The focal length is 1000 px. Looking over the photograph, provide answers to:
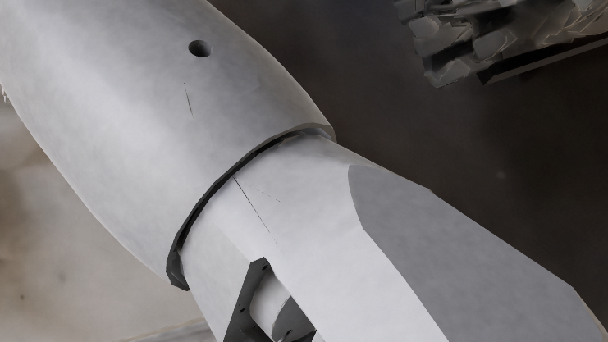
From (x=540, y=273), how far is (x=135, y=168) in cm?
15.7

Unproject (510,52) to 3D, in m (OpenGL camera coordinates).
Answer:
(0.369, 0.213, -1.823)

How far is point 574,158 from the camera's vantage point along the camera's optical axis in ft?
6.734

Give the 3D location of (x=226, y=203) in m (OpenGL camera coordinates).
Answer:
(-0.030, -0.013, -0.383)

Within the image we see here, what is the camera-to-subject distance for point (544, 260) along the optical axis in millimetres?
1920

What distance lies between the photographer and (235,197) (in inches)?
15.03

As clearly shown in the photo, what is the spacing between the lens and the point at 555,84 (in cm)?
212.2

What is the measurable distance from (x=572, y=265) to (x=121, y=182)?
1653 mm

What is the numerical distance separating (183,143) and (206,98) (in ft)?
0.068

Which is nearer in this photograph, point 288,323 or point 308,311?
point 308,311

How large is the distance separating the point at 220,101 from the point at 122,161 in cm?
4.6

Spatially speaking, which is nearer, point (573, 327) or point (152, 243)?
point (573, 327)

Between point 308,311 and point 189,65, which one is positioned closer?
point 308,311

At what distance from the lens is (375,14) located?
203.8 cm

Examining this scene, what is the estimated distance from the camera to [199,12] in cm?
42.7

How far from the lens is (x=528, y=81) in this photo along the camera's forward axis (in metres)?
2.099

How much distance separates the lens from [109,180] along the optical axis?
40.1 cm

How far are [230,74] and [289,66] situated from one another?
1.518 meters

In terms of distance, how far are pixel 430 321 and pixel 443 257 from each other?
2.9 centimetres

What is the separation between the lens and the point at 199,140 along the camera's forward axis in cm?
38.6

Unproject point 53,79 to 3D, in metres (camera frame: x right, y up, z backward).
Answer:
(-0.105, 0.039, -0.416)
